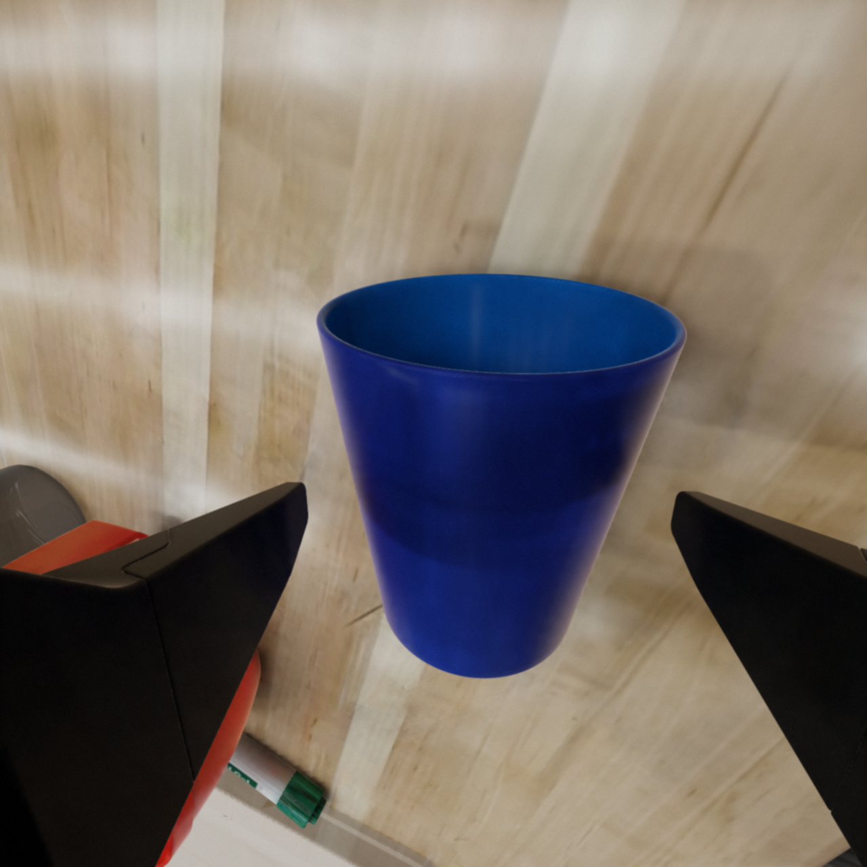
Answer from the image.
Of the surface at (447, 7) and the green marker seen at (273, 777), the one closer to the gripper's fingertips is the surface at (447, 7).
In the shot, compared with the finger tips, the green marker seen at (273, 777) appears lower.
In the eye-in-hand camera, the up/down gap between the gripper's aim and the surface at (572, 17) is 4 inches up.
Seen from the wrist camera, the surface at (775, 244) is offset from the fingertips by 3 inches to the right.
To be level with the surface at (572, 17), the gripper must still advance 2 inches.
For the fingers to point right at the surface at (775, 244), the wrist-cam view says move up.
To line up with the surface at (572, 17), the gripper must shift right.
